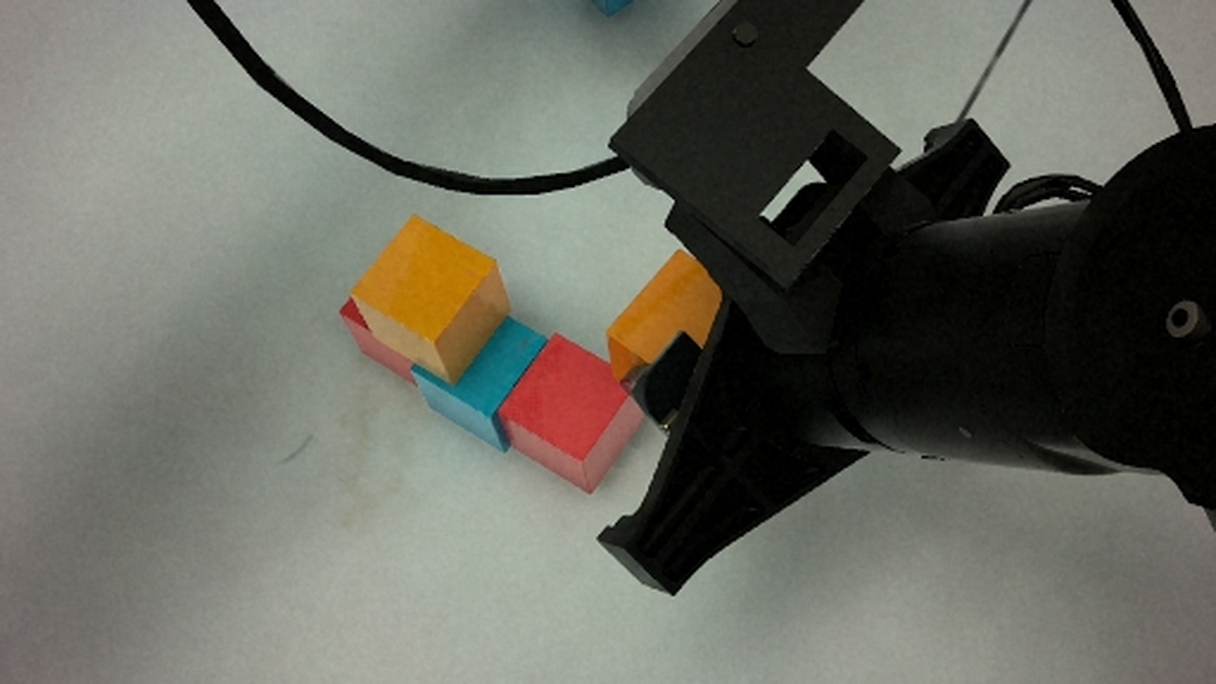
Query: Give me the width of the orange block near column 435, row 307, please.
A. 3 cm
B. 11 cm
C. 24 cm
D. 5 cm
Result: D.
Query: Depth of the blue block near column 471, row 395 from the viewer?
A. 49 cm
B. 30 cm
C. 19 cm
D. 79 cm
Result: A.
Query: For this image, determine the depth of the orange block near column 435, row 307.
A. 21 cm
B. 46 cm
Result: B.
